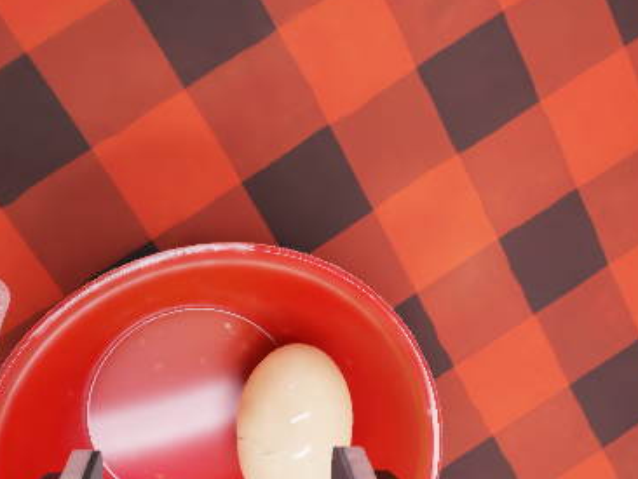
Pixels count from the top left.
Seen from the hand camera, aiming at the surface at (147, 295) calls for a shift up.
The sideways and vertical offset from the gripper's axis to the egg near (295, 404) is 28 mm right and 20 mm down.
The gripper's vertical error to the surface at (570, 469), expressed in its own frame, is 84 mm down.
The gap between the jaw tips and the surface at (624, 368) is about 249 mm.
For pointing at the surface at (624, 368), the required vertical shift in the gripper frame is down.
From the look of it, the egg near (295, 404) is 269 mm from the camera.
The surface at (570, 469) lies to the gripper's right.
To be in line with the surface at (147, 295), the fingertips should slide 26 mm left.
